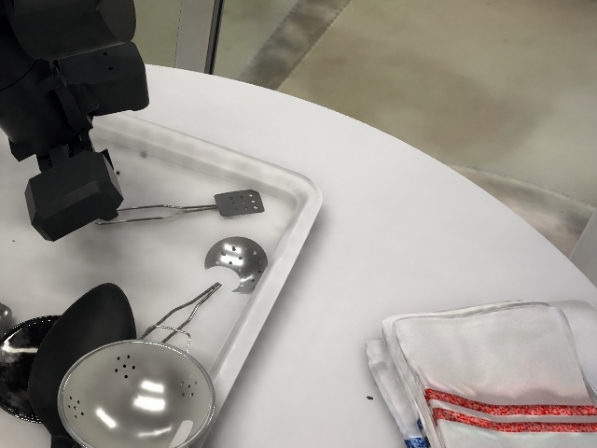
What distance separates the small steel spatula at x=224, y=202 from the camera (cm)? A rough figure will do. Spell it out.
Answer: seventy-six centimetres
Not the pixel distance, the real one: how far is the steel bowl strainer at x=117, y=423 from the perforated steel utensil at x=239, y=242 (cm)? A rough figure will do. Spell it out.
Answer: twenty centimetres
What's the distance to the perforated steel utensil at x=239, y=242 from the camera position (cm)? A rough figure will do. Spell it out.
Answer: seventy-one centimetres
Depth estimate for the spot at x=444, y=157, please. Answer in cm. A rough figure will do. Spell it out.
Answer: two hundred twenty centimetres
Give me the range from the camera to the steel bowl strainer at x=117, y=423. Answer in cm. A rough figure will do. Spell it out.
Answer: fifty-six centimetres
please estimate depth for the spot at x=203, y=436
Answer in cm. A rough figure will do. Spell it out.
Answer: fifty-five centimetres
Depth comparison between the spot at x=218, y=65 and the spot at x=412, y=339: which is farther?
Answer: the spot at x=218, y=65
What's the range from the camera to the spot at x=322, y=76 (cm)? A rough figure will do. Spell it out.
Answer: two hundred thirty-nine centimetres
